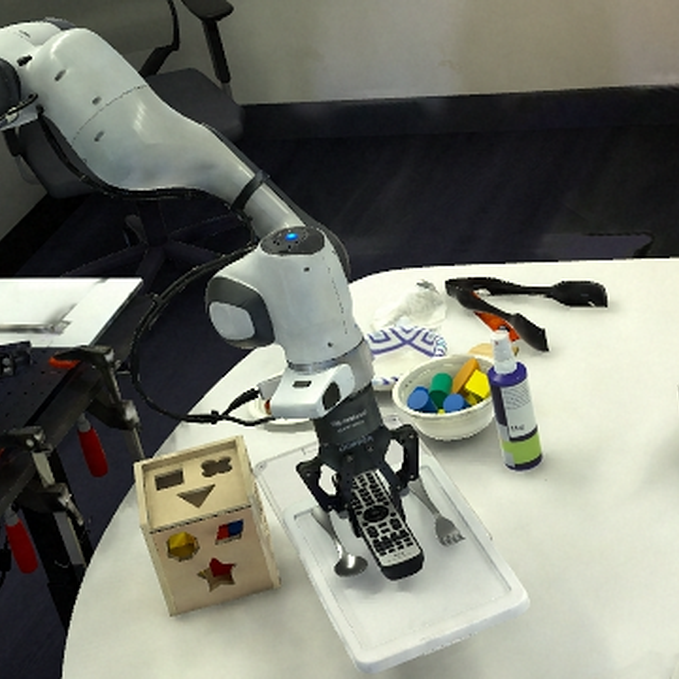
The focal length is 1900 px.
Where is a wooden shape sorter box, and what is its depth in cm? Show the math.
Location: (214, 483)
Opposite edges: (183, 449), (225, 601)
Span in pixels = √((225 − 183)² + (601 − 449)²) = 158 px
Physical span ≈ 19.7 cm
Depth = focal length × physical span ÷ span in pixels = 1900 × 19.7 ÷ 158 = 236.9 cm
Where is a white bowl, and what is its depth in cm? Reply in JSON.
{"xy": [438, 425], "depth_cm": 248.7}
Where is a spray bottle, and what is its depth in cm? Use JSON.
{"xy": [512, 376], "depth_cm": 235.9}
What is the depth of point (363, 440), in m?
2.09
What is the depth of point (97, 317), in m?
2.68
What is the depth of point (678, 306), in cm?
270.1
